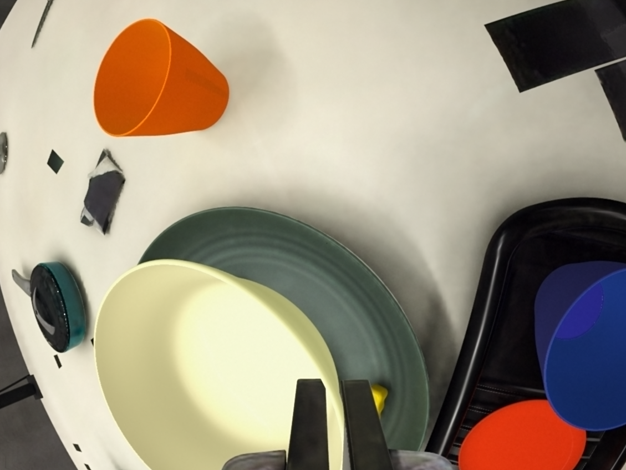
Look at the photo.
Looking at this photo, what's the depth of the blue cup @ (600,355)? Around 14.5 cm.
which one is more distant the dark cloth scrap @ (105,182) or point (13,394) Point (13,394).
How far is the orange cup @ (148,55) from where the picture was taken? Around 21.5 cm.
Please report the distance between the lens and point (503,102). Around 18.0 cm.
Compute the norm of the vector from the orange cup @ (148,55) to the cookware @ (51,319). Around 32.0 cm.
